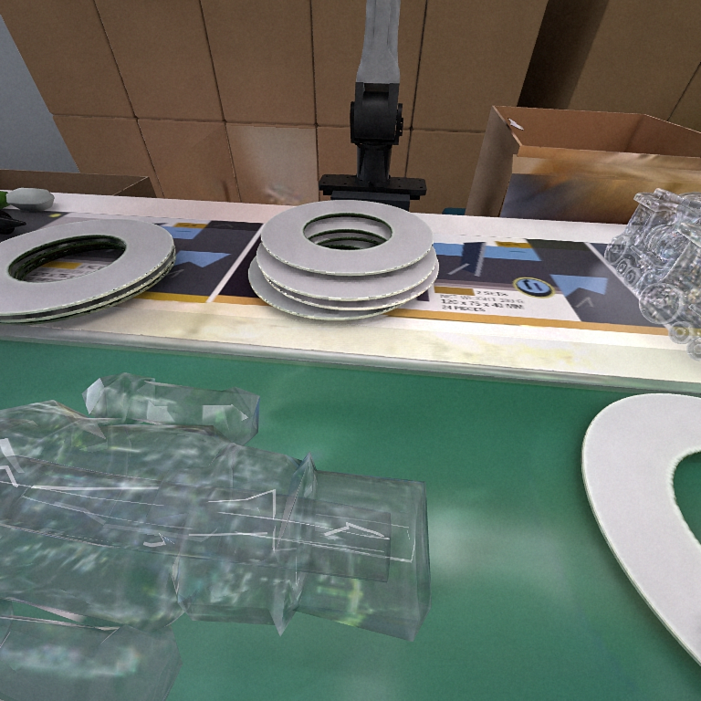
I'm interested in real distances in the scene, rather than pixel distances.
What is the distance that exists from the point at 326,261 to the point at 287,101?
129.5 cm

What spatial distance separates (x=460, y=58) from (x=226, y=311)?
1.355 meters

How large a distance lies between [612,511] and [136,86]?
1841 mm

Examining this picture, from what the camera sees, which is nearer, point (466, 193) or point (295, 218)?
point (295, 218)

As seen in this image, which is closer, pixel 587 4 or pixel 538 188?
pixel 538 188

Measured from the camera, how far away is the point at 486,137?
809 mm

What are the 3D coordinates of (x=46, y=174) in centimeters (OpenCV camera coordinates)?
(-92.0, -53.1, 98.0)

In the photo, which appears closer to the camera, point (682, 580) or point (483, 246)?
point (682, 580)

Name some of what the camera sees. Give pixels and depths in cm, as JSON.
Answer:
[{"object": "white ring", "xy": [659, 538], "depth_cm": 17.0}]

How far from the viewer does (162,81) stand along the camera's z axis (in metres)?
1.246

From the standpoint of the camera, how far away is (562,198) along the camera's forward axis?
0.489 metres

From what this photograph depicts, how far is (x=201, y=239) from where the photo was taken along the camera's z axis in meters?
0.432

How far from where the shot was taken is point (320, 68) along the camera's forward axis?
1173mm

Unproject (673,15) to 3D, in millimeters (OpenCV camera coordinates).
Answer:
(1028, -1066, 1033)

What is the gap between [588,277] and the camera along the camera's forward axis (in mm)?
379

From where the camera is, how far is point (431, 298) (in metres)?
0.341

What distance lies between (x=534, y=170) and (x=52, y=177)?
1306 millimetres

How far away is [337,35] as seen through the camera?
3.642ft
